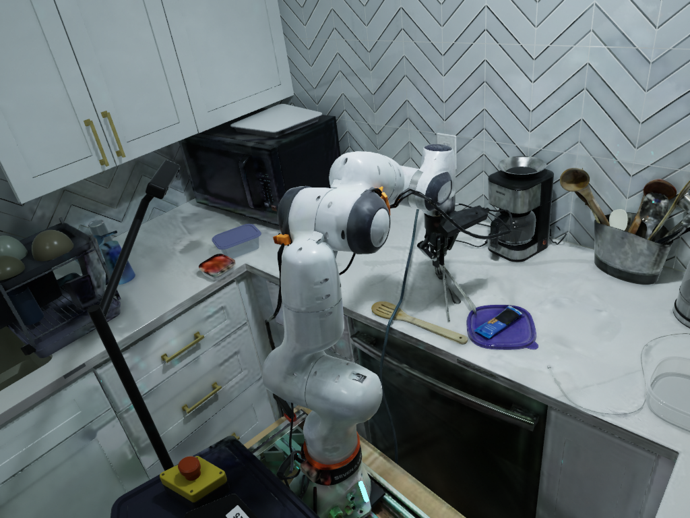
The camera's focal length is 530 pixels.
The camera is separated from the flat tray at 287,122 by 1.9 m.
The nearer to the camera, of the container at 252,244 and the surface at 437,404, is the surface at 437,404.
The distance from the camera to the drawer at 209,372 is 1.9 m.
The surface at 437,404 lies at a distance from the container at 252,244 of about 0.8 m.
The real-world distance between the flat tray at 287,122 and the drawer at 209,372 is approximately 0.9 m.
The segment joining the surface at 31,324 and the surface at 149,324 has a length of 0.4 m.
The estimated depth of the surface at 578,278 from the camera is 1.5 m.
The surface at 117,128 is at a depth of 1.7 m.
